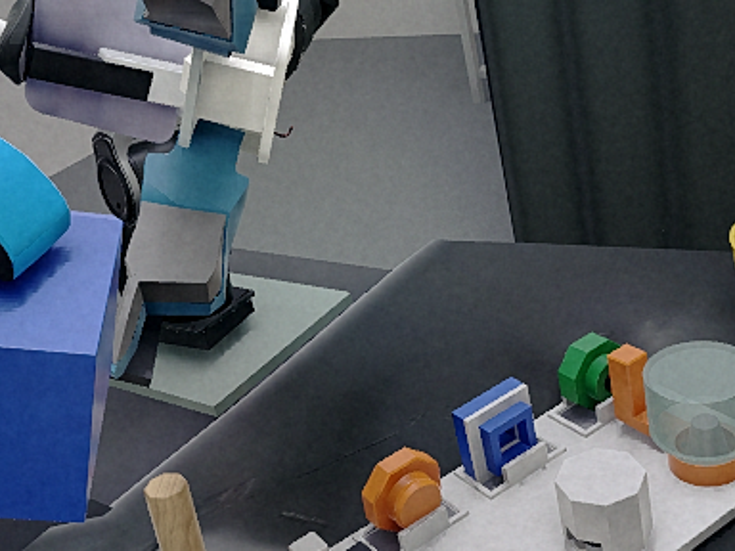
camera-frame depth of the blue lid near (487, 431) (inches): 22
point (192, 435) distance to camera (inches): 31
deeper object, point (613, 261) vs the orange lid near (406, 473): point (613, 261)
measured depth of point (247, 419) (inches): 28
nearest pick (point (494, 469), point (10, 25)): point (10, 25)
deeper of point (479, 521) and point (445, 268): point (445, 268)
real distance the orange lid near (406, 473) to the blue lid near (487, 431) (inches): 2
